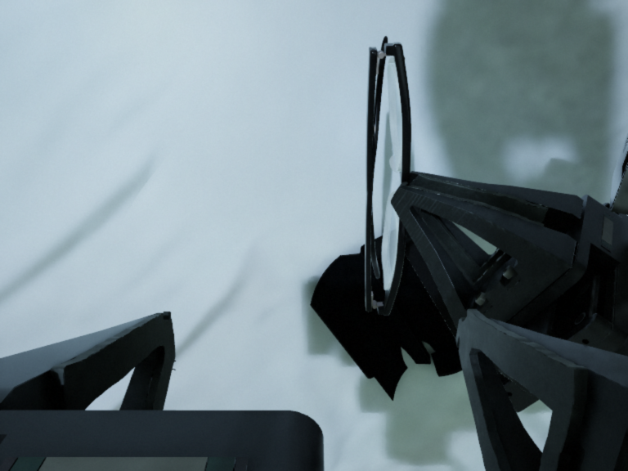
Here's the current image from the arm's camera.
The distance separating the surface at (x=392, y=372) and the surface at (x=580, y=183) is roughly 0.231 m.
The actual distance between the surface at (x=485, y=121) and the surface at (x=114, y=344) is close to 0.305 m.
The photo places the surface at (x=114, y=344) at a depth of 0.113 m.
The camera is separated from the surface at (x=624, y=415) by 0.083 m.
